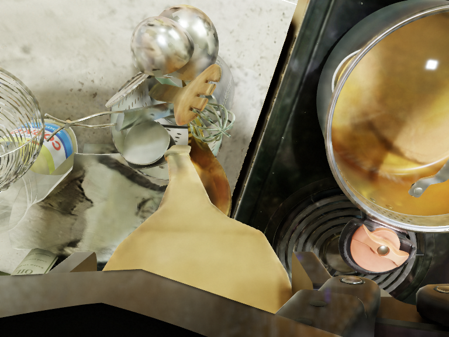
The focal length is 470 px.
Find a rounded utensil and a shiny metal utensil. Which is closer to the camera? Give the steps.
Rounded utensil: at (150, 134), depth ≈ 51.2 cm
Shiny metal utensil: at (169, 46), depth ≈ 41.3 cm
Comparison: 41.3 < 51.2
Closer: shiny metal utensil
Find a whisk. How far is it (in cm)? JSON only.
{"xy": [220, 133], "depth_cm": 44.8}
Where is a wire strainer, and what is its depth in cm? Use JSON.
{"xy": [35, 153], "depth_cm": 45.1}
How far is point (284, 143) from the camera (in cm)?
62.6
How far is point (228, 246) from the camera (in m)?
0.177
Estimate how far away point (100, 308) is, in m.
0.023
